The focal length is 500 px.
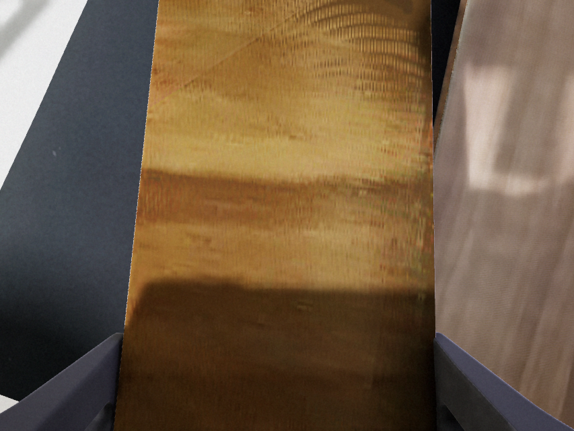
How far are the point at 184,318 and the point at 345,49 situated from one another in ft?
0.233

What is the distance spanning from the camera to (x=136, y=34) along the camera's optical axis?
26.0cm

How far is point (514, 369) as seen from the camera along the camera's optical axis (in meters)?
0.196

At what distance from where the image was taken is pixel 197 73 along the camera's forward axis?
0.384 feet

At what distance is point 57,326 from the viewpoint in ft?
0.756

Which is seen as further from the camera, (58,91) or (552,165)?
(58,91)

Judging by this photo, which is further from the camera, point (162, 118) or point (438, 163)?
point (438, 163)

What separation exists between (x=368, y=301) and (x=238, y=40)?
67 mm

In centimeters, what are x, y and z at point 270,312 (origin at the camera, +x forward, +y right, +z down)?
(10.6, -0.3, 2.0)

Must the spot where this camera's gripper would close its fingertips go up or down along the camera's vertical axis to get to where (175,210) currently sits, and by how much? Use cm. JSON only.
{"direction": "up", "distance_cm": 3.2}

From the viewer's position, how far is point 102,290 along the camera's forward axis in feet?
0.768

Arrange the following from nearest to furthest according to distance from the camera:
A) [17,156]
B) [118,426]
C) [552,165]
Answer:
[118,426], [552,165], [17,156]

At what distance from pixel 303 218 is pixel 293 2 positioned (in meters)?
0.053

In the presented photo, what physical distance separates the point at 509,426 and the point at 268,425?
4.7 cm

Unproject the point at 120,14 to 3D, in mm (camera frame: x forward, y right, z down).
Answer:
(263, -88, -106)

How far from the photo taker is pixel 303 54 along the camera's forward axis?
0.118 meters

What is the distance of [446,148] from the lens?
0.195 metres

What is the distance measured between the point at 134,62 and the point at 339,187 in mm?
186

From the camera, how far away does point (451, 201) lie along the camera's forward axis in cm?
19.5

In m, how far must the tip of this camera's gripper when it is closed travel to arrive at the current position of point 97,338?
0.145

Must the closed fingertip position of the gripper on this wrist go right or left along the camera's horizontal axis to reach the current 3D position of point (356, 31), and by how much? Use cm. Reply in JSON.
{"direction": "right", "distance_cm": 1.9}

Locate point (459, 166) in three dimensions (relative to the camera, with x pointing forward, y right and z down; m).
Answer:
(0.195, 0.066, -0.019)

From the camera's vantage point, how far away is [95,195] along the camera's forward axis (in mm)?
243

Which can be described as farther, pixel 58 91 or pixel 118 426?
pixel 58 91

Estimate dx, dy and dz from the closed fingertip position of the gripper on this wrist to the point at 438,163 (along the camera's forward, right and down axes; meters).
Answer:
(0.081, 0.061, -0.051)

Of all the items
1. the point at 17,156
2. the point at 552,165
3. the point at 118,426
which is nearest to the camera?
the point at 118,426

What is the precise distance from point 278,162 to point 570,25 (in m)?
0.146
